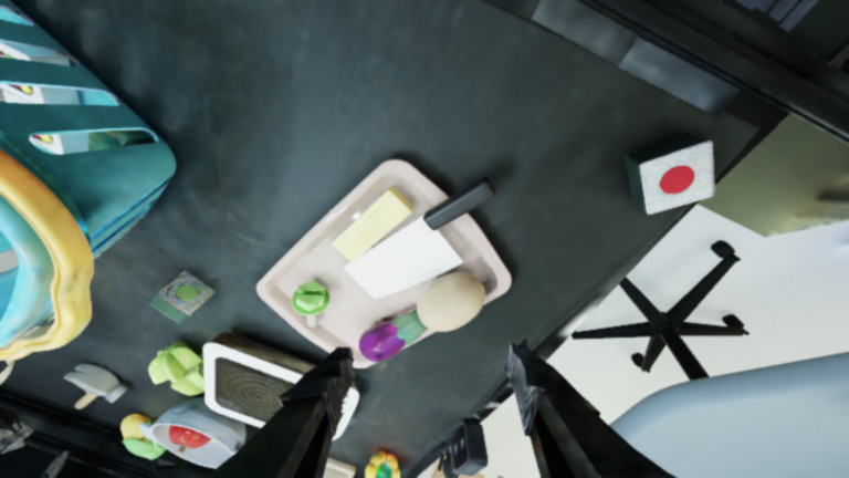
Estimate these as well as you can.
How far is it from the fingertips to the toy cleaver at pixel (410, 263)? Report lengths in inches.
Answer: approx. 5.3 inches
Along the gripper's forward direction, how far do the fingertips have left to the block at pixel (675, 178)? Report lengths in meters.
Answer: approx. 0.086 meters
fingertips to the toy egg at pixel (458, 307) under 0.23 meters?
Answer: yes
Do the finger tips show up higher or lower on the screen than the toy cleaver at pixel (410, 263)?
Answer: lower
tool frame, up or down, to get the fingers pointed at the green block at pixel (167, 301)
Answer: down
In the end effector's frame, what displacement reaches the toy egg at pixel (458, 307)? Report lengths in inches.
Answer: 0.9 inches to the right, 1.9 inches down and 3.8 inches forward
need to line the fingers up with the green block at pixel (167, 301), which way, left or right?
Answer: left
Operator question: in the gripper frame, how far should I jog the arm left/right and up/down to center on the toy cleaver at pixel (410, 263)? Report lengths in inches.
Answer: 0.6 inches to the left and 1.1 inches down
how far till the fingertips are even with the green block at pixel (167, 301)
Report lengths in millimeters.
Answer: approx. 149 millimeters
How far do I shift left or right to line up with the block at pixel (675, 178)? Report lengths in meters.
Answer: 0.152 meters to the right
